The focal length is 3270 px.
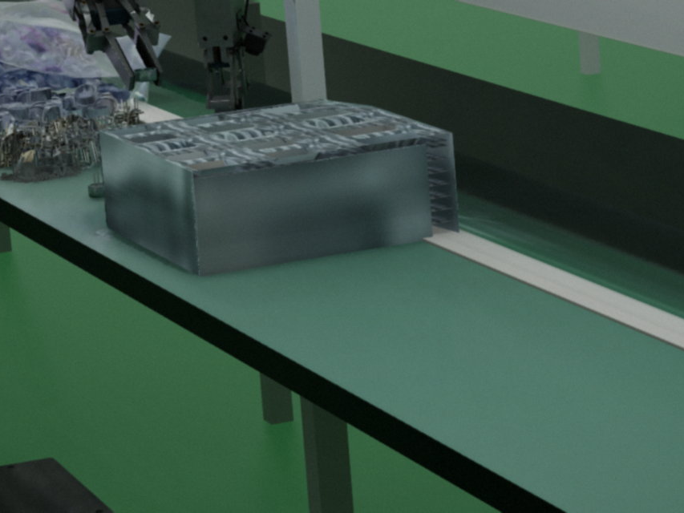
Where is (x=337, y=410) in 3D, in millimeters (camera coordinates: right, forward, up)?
(-3, 2819, -133)

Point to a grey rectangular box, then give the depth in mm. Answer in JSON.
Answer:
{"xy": [237, 183], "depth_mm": 3266}

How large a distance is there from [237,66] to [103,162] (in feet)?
6.35

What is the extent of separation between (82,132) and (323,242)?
0.72 metres

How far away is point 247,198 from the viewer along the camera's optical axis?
3.27 metres

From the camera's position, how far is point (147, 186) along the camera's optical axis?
11.111 ft

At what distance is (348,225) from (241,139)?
0.590 feet

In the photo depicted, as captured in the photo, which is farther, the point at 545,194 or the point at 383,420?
the point at 545,194

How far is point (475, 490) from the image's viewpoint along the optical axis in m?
2.56

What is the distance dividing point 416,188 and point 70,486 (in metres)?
0.97

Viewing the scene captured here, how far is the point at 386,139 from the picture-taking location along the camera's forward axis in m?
3.35

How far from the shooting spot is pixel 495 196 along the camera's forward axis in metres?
3.56

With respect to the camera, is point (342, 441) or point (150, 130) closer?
point (150, 130)

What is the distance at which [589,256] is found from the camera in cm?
323.3

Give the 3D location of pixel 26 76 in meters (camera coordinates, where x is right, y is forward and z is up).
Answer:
(-0.434, 4.488, 0.248)

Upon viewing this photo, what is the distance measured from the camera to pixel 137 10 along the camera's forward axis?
12.828ft

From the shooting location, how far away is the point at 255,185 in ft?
10.74

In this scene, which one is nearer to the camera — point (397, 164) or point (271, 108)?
point (397, 164)
